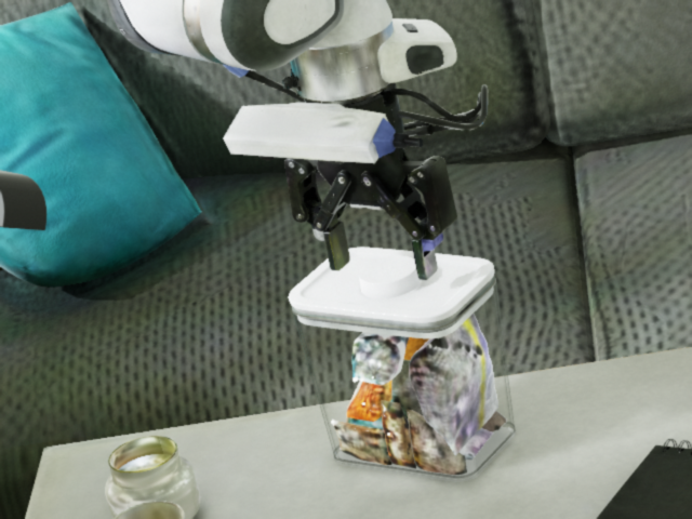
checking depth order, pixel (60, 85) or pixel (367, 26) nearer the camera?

pixel (367, 26)

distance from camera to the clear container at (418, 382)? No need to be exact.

2.2 metres

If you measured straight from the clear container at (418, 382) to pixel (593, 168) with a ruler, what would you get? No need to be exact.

0.8 metres

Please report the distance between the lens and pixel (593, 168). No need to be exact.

3.0 metres

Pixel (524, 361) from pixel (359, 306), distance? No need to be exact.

0.4 metres

